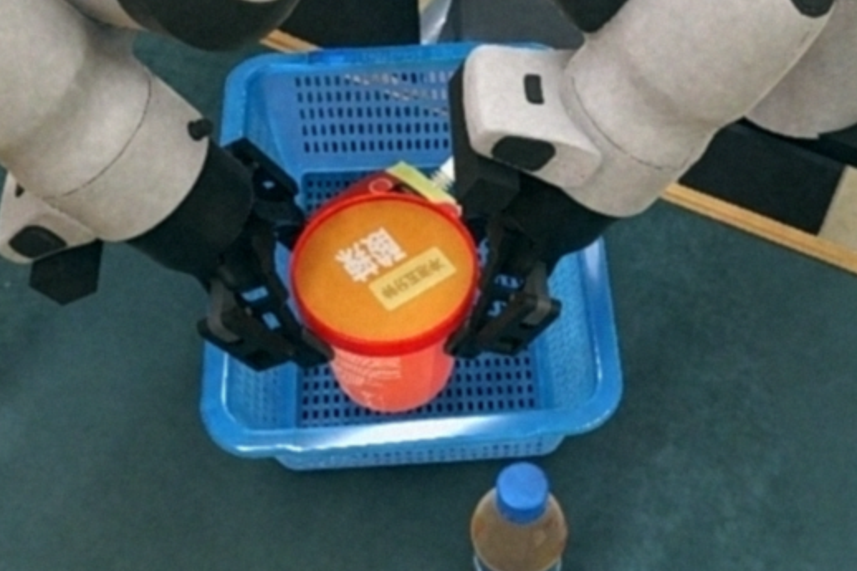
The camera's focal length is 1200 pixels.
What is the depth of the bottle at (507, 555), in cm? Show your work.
True size ≈ 5.5 cm
Edge pixels: (473, 554), (560, 559)
Size in the image = √((560 − 473)² + (559 − 554)²) = 87 px
Depth = focal length × true size ÷ size in the image = 1200 × 5.5 ÷ 87 = 75.9 cm
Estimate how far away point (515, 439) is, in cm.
75.7
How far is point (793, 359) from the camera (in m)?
0.925
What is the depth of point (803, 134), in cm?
103.1
